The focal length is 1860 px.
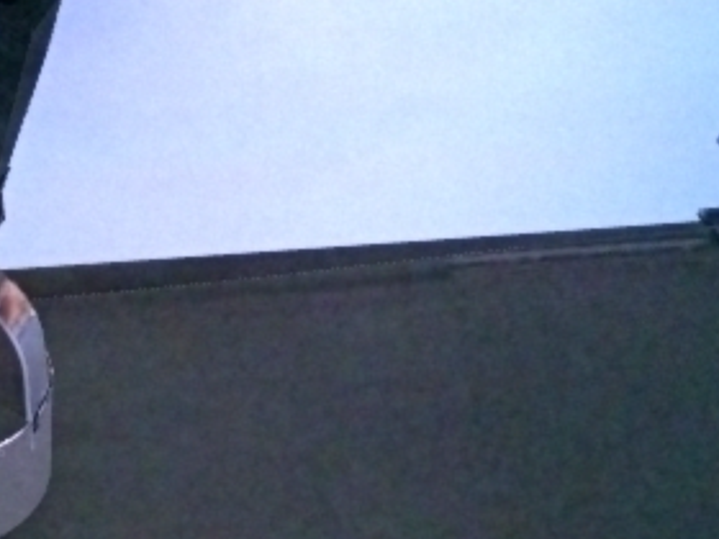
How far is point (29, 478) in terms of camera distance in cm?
45.5

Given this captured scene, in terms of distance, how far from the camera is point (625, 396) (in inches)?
22.64

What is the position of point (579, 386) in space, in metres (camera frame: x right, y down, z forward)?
(0.067, 0.036, 0.576)

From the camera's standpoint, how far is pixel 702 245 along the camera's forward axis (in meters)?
0.634

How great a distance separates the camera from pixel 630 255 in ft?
2.054

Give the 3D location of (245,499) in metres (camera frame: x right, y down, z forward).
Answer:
(-0.032, 0.065, 0.525)

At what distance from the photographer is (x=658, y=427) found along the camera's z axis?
567 millimetres

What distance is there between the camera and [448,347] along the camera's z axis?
1.910ft

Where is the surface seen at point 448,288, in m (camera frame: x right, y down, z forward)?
(0.028, 0.006, 0.603)

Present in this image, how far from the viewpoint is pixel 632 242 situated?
24.83 inches

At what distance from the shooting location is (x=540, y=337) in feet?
1.938

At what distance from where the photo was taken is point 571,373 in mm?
580
